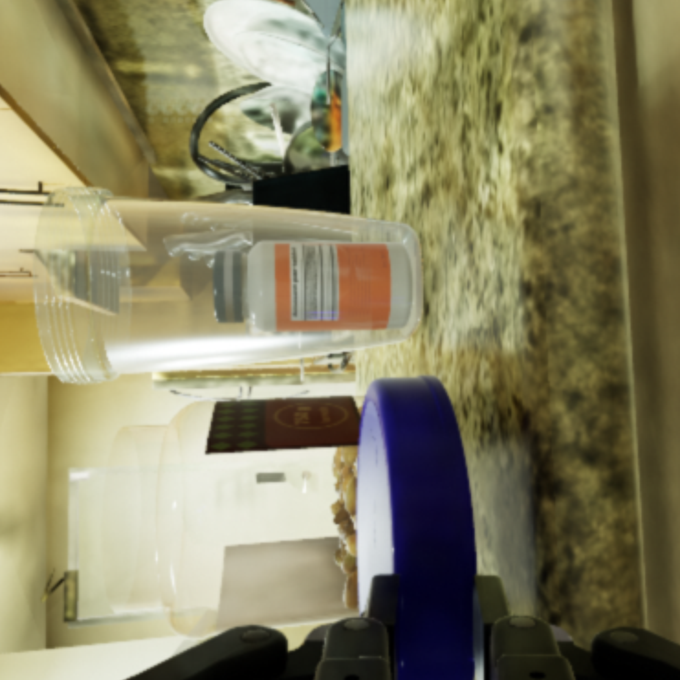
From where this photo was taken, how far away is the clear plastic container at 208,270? I'd estimate 33.6cm.
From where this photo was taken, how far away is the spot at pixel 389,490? I'd estimate 18.6cm.
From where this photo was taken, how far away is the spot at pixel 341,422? I'd estimate 41.1cm.
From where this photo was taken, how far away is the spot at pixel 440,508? I'd estimate 18.0cm.
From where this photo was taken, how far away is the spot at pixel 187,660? I'd estimate 12.3cm.
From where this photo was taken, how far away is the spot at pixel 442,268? I'd estimate 32.6cm.
